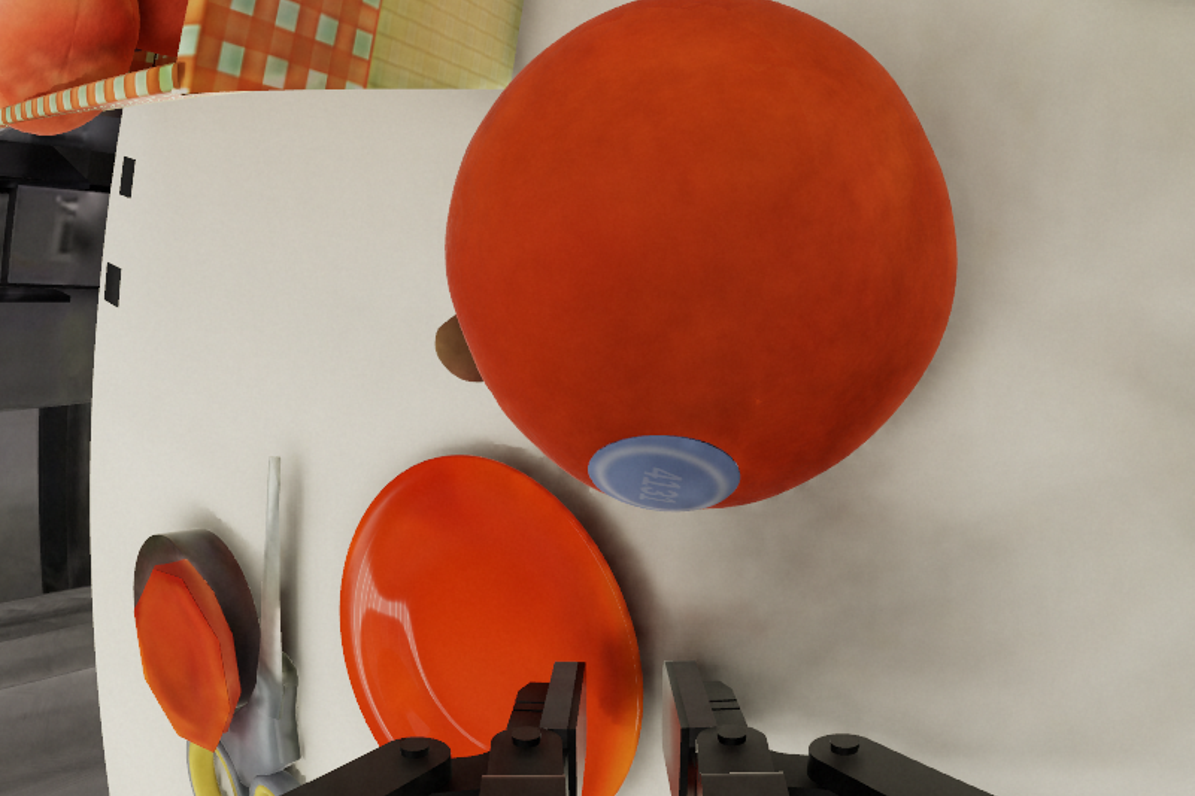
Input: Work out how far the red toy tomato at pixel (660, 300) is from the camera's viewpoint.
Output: approximately 10.1cm
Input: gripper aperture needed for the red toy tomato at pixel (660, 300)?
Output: approximately 7.2cm
